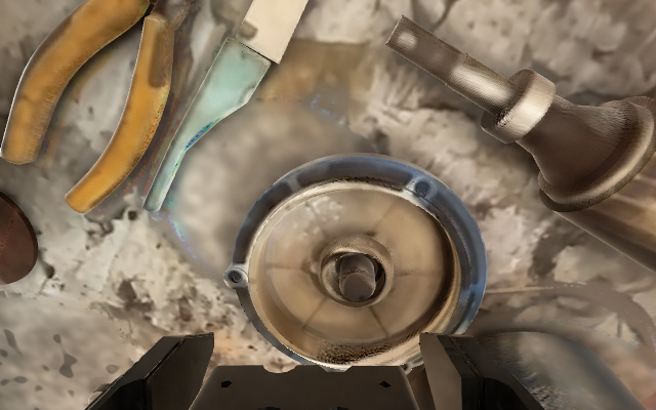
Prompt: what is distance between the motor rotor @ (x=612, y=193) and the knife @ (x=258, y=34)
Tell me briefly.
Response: Looks like 139 millimeters.

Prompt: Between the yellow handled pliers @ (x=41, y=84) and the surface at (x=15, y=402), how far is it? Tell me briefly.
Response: roughly 214 millimeters

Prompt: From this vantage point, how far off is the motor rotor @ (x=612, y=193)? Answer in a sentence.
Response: The depth is 119 millimeters.

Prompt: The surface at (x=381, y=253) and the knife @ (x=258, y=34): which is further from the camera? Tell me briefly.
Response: Farther: the surface at (x=381, y=253)

